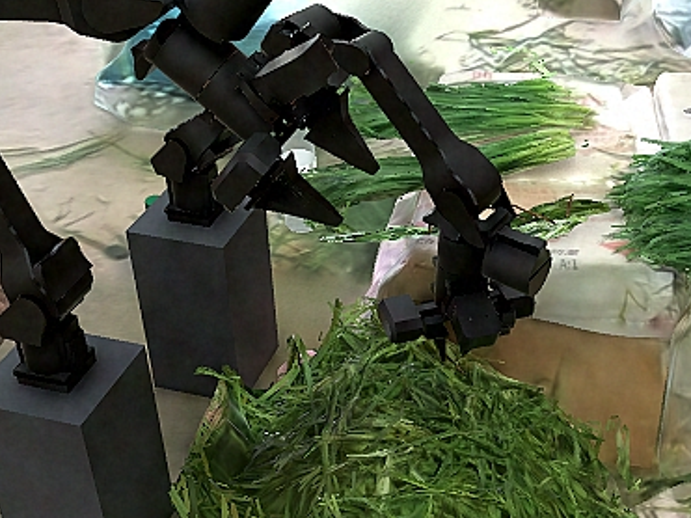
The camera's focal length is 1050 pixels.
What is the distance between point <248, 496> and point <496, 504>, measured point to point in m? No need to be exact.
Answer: roughly 0.3 meters
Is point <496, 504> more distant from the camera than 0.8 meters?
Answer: yes
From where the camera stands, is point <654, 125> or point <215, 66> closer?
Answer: I'd say point <215, 66>.
